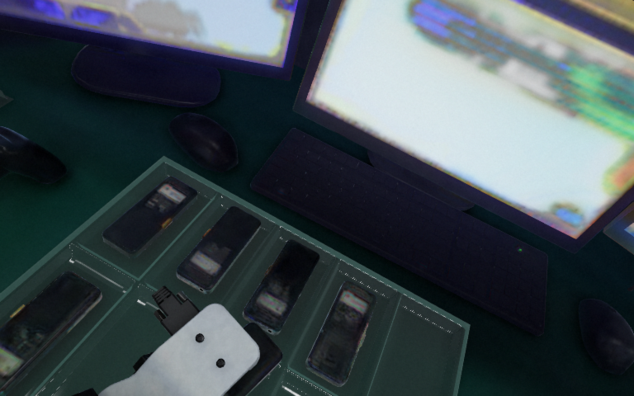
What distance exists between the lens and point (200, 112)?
0.630 meters

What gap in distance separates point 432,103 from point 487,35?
95mm

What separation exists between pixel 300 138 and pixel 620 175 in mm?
415

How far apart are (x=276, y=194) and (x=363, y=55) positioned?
8.34 inches

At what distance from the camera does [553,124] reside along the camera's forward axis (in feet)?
1.550

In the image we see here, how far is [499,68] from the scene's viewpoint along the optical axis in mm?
461

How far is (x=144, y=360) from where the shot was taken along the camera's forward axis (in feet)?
0.917

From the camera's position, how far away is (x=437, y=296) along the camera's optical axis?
530 millimetres

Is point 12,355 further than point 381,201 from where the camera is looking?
No

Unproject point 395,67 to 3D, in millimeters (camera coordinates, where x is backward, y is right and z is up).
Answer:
(-499, 97, 161)

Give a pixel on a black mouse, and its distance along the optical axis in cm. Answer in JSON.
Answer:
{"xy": [208, 133], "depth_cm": 55.1}

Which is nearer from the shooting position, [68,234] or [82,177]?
[68,234]

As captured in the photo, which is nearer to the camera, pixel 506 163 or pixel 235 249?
pixel 235 249

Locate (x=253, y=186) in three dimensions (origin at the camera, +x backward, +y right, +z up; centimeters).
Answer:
(-55.4, -8.8, 1.5)

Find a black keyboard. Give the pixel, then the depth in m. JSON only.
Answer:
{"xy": [306, 164], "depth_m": 0.594}

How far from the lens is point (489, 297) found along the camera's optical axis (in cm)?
53.6

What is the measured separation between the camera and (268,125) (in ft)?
2.142

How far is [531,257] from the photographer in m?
0.595

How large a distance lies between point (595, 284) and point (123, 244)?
0.670 m
